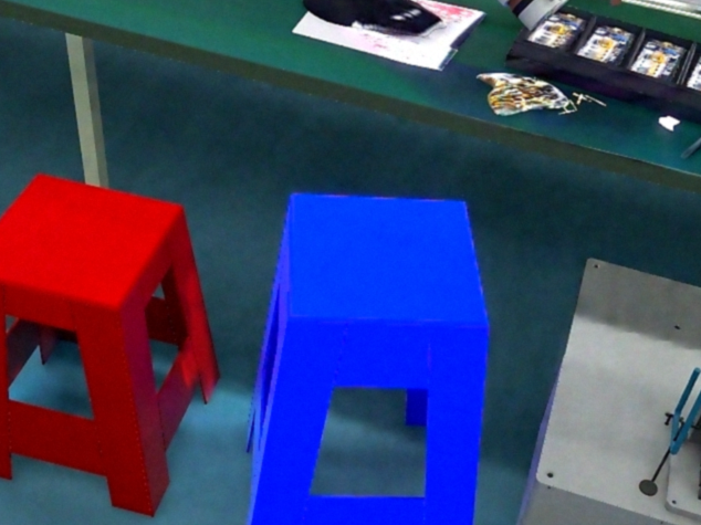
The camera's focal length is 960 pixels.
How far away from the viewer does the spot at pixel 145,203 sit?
171cm.
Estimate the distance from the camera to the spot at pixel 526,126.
158cm.
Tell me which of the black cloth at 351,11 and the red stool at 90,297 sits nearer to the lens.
The red stool.
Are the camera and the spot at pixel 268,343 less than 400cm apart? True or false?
True.
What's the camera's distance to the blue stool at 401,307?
134cm.
